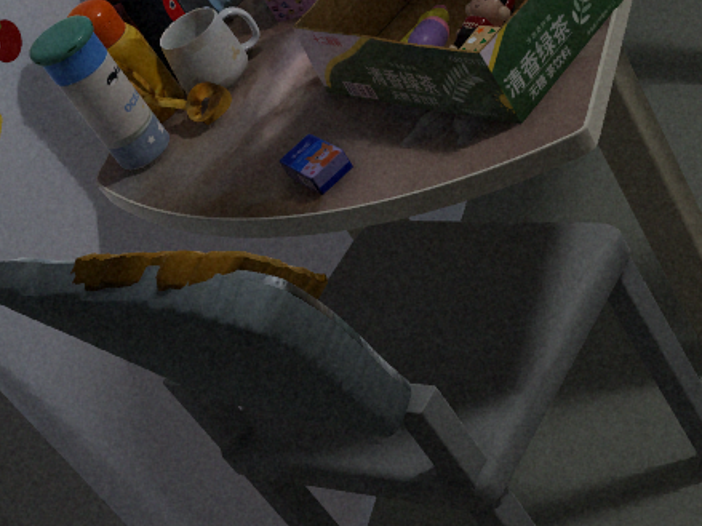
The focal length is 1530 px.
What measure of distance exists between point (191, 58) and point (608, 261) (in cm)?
56.2

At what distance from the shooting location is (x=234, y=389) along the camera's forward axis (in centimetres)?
165.6

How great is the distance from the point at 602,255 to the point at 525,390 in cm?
20.7

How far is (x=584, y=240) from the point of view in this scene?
1.844 m

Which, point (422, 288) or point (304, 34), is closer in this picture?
point (304, 34)

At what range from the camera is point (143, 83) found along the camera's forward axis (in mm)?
1873

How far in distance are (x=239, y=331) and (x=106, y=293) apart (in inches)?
6.66

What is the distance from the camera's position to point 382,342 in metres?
1.895

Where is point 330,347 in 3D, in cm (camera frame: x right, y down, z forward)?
(-2.0, 8.0, 145.4)

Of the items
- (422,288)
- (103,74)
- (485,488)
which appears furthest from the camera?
(422,288)

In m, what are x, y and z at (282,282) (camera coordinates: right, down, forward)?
(-0.062, 0.017, 1.388)

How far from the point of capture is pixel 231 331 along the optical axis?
1.390 metres

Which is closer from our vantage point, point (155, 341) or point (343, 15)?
point (155, 341)

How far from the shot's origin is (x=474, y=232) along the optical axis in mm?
1958

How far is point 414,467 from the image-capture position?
5.643 ft

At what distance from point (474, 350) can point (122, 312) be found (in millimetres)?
492

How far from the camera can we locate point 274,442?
1.866 metres
